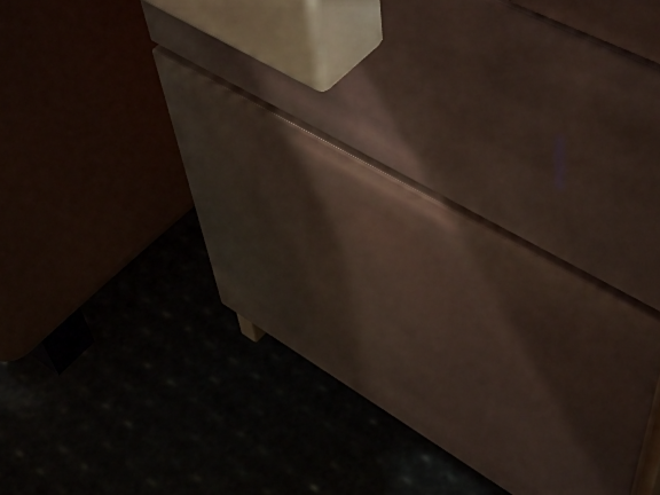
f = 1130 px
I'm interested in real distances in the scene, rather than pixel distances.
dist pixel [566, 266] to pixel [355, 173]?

Roughly 5.7 in in a straight line.

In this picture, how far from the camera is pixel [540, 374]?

About 27.2 in from the camera.

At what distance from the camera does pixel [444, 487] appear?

Close to 35.9 in.

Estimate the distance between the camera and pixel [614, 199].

Somewhere near 21.3 in.

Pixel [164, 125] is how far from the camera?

It's about 37.0 in away.

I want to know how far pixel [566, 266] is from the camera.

Depth: 23.9 in.

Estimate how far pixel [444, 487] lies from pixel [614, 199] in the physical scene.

About 17.0 in apart.

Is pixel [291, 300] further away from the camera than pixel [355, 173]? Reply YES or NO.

YES.

